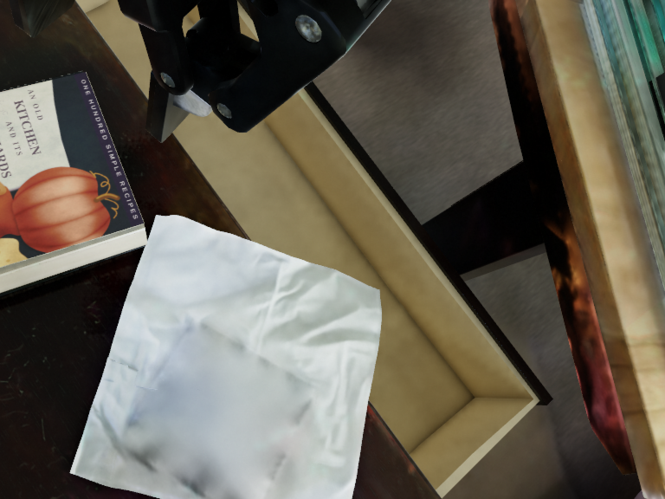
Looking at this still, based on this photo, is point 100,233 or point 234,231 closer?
point 100,233

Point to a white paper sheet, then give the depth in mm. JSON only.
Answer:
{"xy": [285, 359], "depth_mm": 478}

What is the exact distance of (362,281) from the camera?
0.825 m

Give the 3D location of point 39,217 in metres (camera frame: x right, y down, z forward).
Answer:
(-0.199, -0.022, 0.388)

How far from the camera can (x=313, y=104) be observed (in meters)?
0.716

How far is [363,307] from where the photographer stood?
1.684 ft

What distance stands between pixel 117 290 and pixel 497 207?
0.484 metres

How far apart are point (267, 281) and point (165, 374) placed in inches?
4.27

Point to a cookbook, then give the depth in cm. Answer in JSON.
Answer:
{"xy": [74, 201], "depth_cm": 39.8}

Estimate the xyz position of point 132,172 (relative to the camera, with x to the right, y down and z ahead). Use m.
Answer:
(-0.165, -0.063, 0.476)

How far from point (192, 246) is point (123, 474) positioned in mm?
178

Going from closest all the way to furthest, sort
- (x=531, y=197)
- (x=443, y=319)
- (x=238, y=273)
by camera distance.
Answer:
(x=238, y=273)
(x=531, y=197)
(x=443, y=319)

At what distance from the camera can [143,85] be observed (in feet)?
2.605

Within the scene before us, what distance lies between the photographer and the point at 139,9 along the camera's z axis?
5.22 inches

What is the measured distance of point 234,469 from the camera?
447 mm

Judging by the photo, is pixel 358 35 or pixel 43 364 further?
pixel 43 364

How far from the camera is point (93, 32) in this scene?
1.616 feet

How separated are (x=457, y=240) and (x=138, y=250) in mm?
506

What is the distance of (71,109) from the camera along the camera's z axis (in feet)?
1.373
